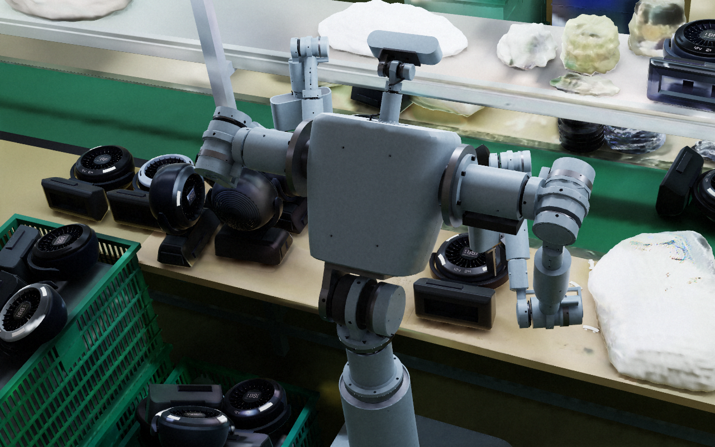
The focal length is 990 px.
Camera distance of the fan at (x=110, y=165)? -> about 307 cm
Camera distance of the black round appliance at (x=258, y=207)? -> about 262 cm
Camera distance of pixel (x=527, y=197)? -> about 187 cm
